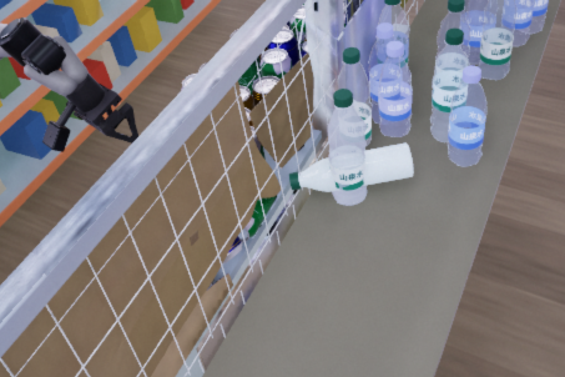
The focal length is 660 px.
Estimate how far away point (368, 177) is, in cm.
115.2
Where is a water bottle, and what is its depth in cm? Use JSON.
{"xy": [343, 140], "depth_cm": 107.5}
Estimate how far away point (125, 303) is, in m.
0.85
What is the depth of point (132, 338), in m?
0.87
